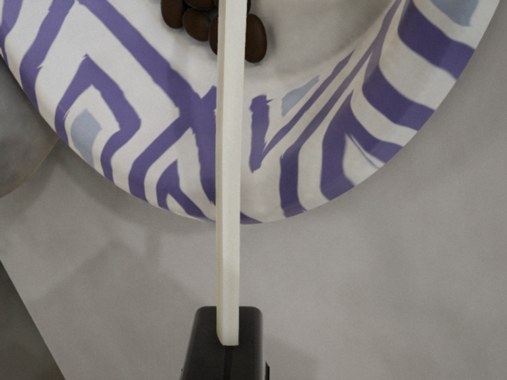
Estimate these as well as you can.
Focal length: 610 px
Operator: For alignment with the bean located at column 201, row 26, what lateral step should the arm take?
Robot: Left by 0.9 cm
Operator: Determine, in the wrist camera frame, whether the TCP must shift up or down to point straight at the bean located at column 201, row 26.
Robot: Up
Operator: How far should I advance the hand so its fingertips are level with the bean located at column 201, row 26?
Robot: 4.4 cm
